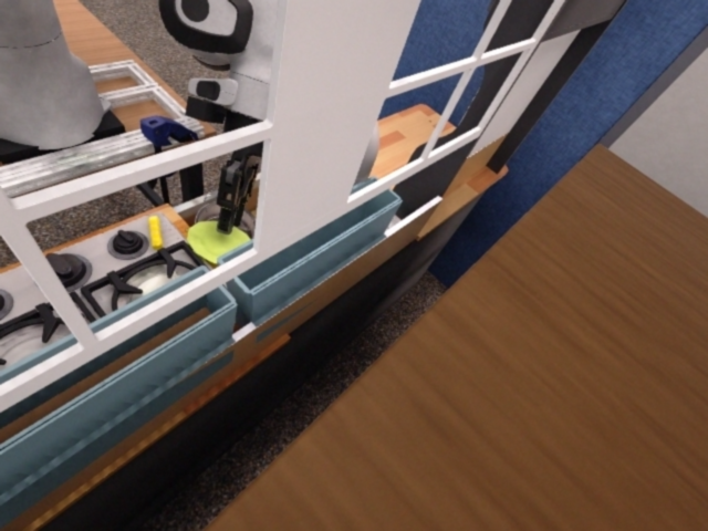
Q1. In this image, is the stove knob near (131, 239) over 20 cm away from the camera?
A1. Yep.

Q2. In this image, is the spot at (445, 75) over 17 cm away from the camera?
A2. Yep.

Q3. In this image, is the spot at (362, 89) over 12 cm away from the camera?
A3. Yep.

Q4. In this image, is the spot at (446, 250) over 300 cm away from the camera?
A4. Nope.

